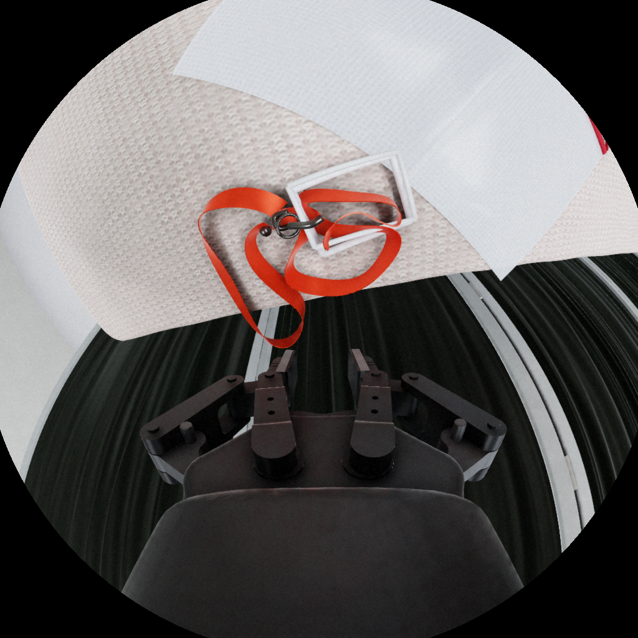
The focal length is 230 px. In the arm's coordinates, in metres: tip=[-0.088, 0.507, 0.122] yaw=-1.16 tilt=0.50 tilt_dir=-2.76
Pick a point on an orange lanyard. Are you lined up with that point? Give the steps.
Orange lanyard: pixel (288, 219)
Where the gripper would land: (323, 292)
Error right in the picture ≈ -0.022 m
Error up in the picture ≈ 0.079 m
Picture right, in the arm's axes = (cos(yaw), sin(yaw)) = (cos(-1.16), sin(-1.16)) = (0.399, -0.917)
Picture up, in the arm's axes = (-sin(yaw), cos(yaw)) = (0.917, 0.399)
Move = error right × picture right + error up × picture up = -0.022 × (0.399, -0.917) + 0.079 × (0.917, 0.399) = (0.064, 0.052) m
Target = tip + move = (-0.088, 0.507) + (0.064, 0.052) = (-0.024, 0.559) m
Distance to move = √(0.064² + 0.052²) = 0.082 m
Lined up (within 0.02 m)? 0.082 ≥ 0.02, so no
